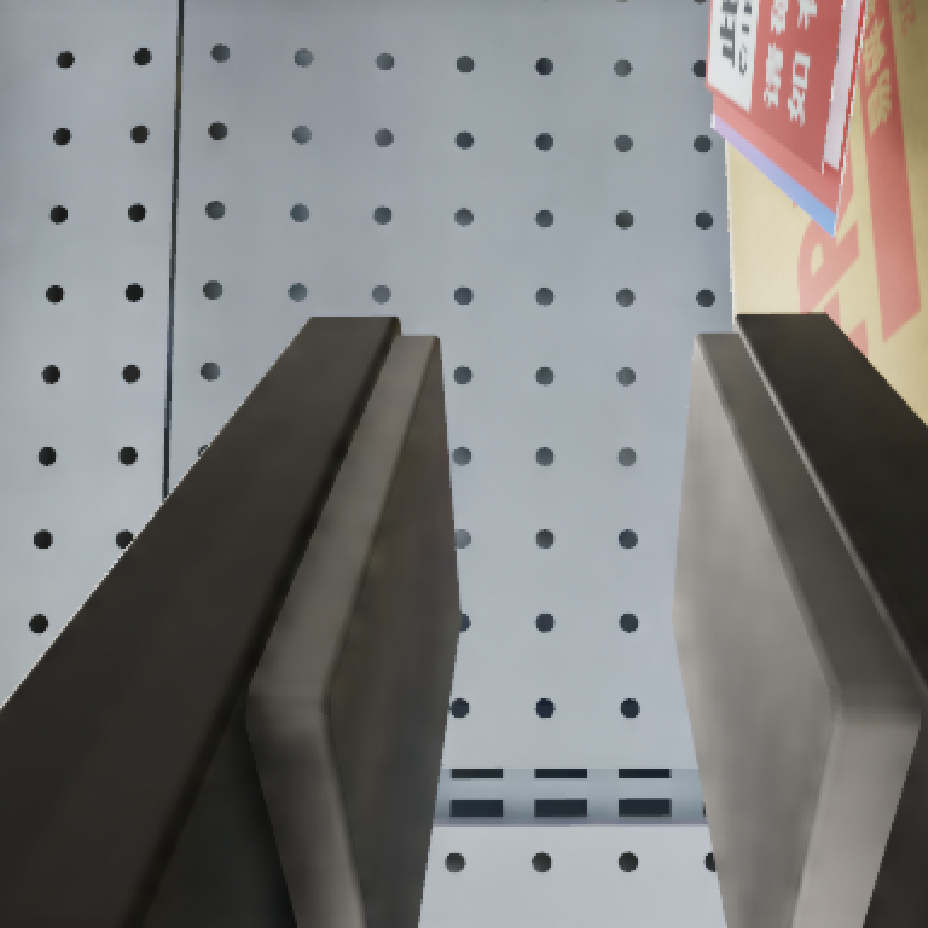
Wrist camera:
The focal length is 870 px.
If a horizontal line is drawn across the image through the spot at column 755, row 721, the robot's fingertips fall above it.
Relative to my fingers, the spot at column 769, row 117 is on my right.
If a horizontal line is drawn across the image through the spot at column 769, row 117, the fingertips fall below it.
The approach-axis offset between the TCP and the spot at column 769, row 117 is 32 millimeters.
